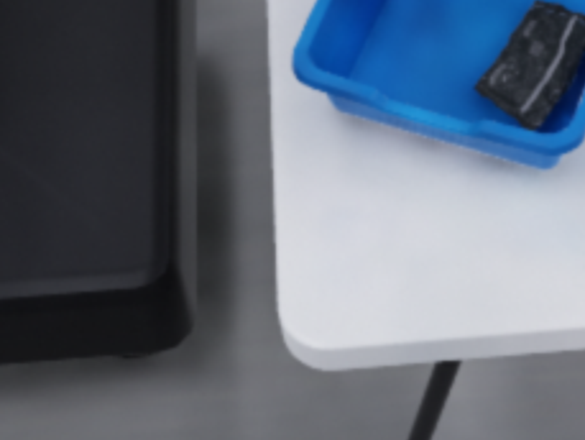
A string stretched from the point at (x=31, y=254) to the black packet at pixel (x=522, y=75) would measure 76 centimetres.
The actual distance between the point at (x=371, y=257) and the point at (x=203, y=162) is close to 99 centimetres.
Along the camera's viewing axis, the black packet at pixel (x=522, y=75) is 142 centimetres out.
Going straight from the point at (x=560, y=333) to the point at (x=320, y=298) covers 19 centimetres.
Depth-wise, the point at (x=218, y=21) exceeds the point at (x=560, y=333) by 113 centimetres.
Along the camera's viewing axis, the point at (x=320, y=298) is 136 centimetres out.
